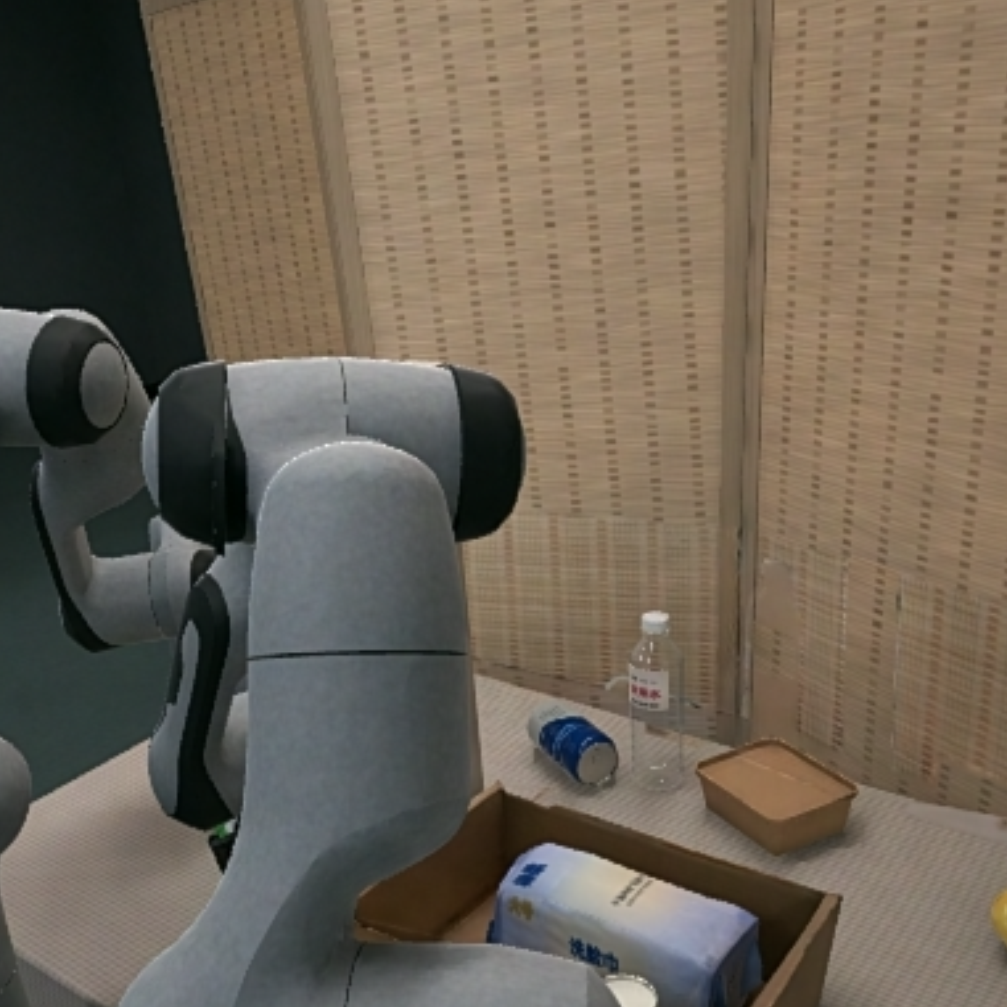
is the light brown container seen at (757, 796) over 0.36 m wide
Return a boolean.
False

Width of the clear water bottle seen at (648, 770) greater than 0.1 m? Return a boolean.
False

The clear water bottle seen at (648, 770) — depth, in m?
Roughly 1.4 m.

